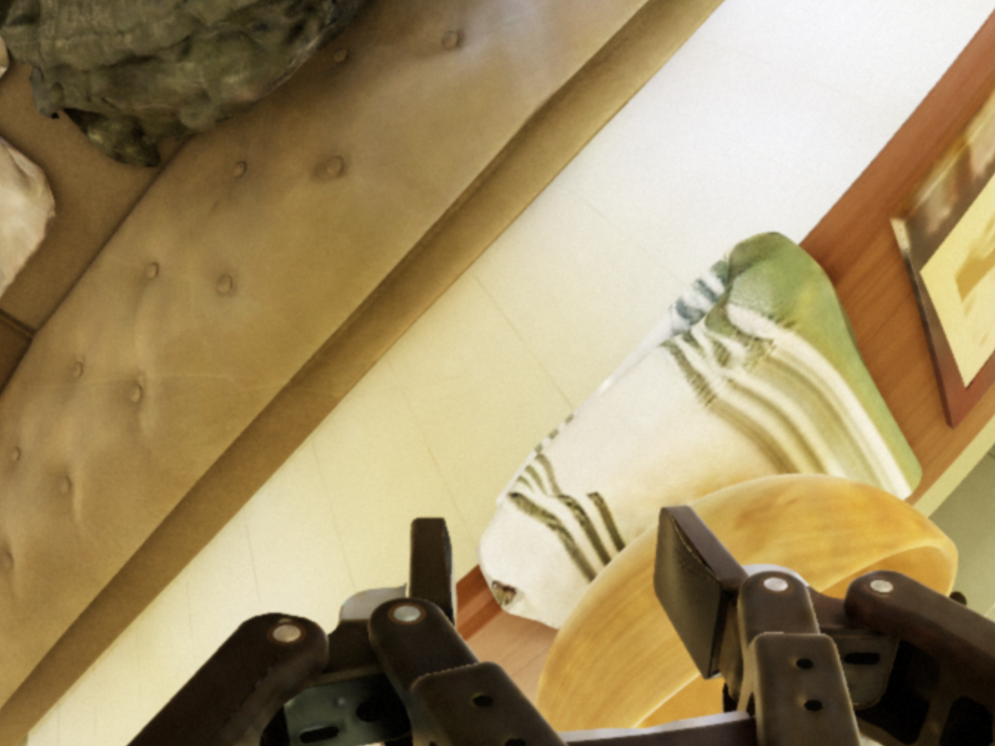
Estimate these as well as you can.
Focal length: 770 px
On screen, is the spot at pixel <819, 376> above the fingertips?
yes

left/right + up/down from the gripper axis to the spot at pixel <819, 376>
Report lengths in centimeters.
right: 20.8 cm, down: 2.6 cm

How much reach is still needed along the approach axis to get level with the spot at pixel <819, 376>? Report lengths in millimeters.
roughly 248 mm

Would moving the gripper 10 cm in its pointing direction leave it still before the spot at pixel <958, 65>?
yes

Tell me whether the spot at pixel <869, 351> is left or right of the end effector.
right

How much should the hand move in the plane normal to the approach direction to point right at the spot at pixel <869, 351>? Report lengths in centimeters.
right: 26.3 cm, down: 1.8 cm

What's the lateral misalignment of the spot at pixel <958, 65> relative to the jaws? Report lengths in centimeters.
right: 31.1 cm

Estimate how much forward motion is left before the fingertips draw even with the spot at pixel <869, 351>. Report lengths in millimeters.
roughly 276 mm

